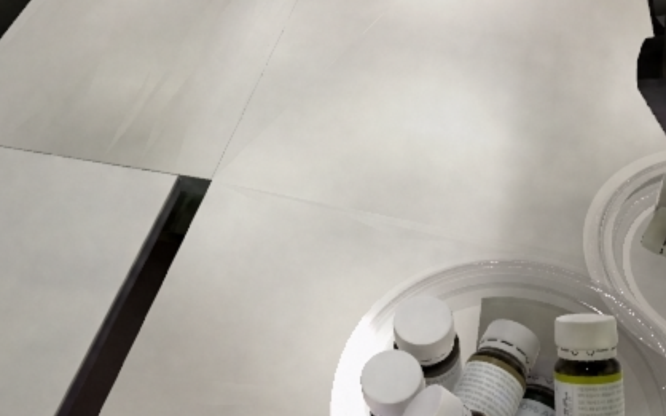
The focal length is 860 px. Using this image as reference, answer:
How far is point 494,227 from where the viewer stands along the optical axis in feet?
1.399

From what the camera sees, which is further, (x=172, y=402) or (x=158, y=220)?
(x=158, y=220)

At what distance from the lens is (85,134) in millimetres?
492

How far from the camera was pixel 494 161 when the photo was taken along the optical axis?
0.454m

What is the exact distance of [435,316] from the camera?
303 mm

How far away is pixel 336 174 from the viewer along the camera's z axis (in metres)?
0.457

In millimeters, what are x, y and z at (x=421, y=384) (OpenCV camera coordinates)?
(29, 59, 287)

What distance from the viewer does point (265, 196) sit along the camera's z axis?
1.482ft

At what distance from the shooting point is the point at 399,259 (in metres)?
0.419

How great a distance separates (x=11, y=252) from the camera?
442 mm

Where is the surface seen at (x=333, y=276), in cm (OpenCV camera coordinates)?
(0.0, 3.3, 41.6)

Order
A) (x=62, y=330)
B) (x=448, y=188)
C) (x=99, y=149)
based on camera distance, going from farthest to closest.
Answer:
1. (x=99, y=149)
2. (x=448, y=188)
3. (x=62, y=330)

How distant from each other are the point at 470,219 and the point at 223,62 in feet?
0.613

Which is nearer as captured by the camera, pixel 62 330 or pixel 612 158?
pixel 62 330

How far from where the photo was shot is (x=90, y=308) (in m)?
0.416

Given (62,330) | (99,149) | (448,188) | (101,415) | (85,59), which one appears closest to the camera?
(101,415)

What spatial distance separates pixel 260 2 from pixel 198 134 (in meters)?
0.119

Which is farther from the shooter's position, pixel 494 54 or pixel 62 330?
pixel 494 54

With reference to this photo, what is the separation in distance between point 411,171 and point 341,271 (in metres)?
0.073

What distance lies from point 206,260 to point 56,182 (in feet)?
0.337

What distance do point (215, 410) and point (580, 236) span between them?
0.628ft

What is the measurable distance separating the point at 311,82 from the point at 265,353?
0.180 m

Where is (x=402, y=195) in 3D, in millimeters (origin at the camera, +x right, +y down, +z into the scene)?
(36, -7, 445)
